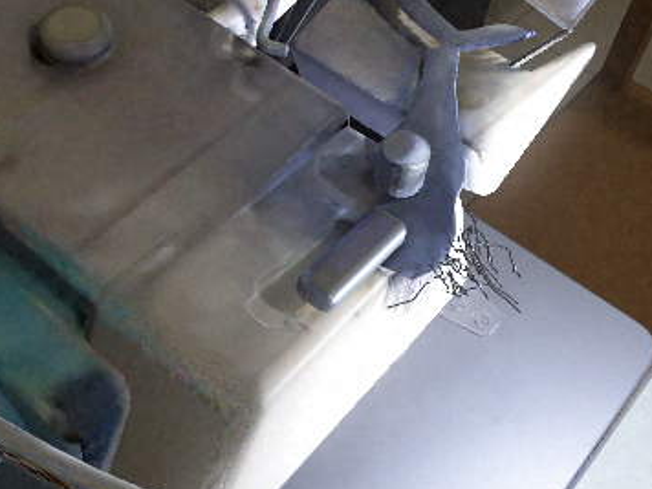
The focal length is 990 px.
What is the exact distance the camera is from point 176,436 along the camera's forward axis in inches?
9.18

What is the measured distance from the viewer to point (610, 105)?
1.05m

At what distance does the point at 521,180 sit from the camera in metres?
0.97

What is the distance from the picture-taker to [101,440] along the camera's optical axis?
237mm

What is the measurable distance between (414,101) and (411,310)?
0.06 meters

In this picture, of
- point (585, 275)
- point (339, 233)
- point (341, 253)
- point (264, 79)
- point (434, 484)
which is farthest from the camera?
point (585, 275)

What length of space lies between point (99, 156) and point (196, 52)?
0.05 meters

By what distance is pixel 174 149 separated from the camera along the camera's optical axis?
0.855ft

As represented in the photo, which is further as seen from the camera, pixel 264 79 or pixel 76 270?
pixel 264 79

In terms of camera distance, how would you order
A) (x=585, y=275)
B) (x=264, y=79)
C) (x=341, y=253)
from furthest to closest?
(x=585, y=275) > (x=264, y=79) > (x=341, y=253)

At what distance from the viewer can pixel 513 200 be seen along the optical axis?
953 mm

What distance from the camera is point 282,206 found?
25.3cm

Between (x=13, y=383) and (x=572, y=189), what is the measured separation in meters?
0.80

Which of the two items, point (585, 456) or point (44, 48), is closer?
point (44, 48)

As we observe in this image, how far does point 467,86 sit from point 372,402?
126 mm

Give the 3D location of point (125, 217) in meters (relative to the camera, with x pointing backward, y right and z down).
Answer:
(-0.247, -0.050, -0.007)

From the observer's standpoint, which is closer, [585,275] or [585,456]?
[585,456]

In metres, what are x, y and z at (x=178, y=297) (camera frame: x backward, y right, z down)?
(-0.233, -0.035, 0.013)

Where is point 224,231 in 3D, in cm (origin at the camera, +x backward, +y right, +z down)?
(-24.6, -2.5, -0.3)

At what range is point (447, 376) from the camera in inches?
13.91

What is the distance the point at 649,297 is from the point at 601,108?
0.24 metres

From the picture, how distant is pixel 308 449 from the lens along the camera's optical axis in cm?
26.9

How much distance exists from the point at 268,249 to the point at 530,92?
0.266ft
